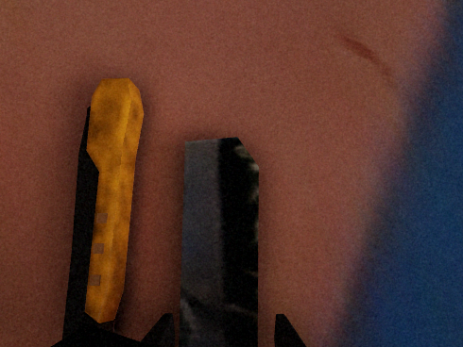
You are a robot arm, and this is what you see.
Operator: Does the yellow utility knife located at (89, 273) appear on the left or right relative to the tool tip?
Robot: left
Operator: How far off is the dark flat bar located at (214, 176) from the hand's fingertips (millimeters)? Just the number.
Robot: 60
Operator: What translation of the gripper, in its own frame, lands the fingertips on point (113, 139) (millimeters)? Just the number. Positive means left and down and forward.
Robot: [+47, -59, +46]
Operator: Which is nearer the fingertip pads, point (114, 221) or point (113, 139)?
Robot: point (114, 221)
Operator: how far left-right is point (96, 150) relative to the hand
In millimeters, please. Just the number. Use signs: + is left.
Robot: +54
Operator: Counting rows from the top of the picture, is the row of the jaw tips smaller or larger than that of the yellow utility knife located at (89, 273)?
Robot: larger
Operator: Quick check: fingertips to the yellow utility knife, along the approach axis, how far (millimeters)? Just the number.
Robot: 11
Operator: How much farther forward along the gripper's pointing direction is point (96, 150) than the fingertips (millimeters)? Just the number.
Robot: 44
